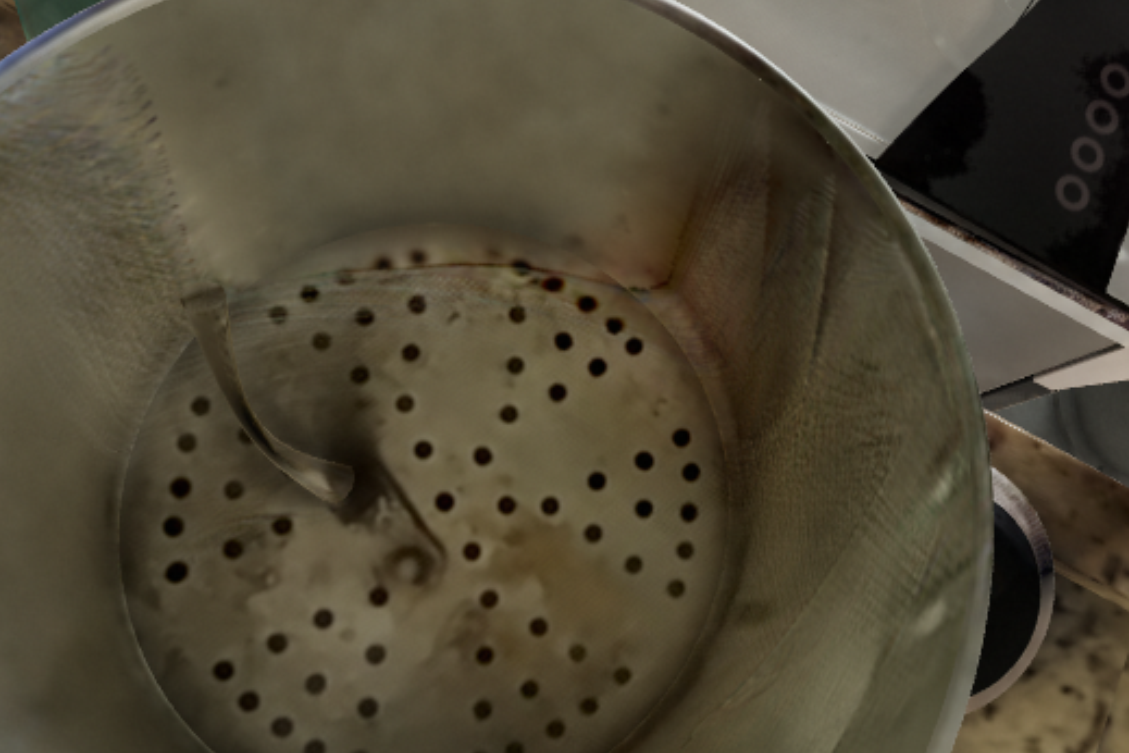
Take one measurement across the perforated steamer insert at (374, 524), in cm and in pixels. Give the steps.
Actual span ≈ 13.2 cm
Opposite edges: (120, 524), (728, 524)
Span in the image = 728 − 120 = 608 px
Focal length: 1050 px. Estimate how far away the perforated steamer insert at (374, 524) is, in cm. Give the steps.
Depth = focal length × actual span / span in the image = 1050 × 13.2 / 608 = 22.8 cm
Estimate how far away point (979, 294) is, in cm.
50.6
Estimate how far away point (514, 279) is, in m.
0.251
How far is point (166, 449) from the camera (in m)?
0.227
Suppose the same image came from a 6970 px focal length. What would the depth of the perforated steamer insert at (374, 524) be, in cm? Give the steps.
Depth = focal length × actual span / span in the image = 6970 × 13.2 / 608 = 151.3 cm
